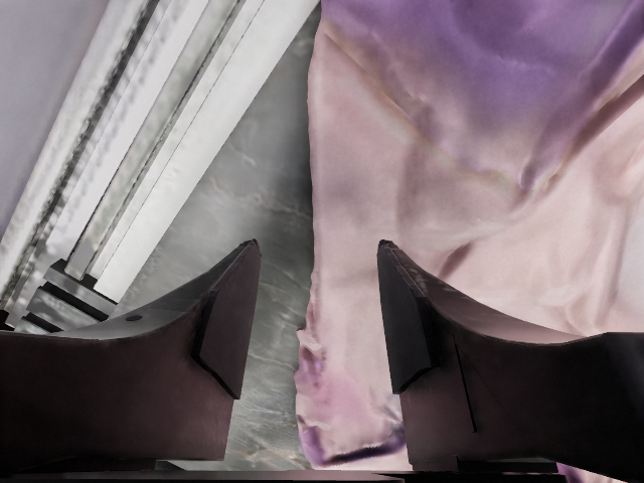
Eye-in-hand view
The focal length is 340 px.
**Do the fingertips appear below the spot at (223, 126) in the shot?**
Yes.

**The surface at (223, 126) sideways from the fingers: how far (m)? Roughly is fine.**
Best guess: 0.05 meters to the left.

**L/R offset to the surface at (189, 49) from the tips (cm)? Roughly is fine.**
Looks like 6 centimeters to the left.

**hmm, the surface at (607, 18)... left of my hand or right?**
Pretty sure it's right.

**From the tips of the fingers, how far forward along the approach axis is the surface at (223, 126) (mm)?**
Still 62 millimeters.

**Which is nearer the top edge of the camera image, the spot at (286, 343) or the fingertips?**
The fingertips are closer to the top edge than the spot at (286, 343).

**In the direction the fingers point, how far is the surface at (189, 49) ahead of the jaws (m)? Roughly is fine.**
The surface at (189, 49): 0.08 meters.

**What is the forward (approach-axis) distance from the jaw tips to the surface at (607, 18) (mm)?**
62 millimeters from the fingertips.

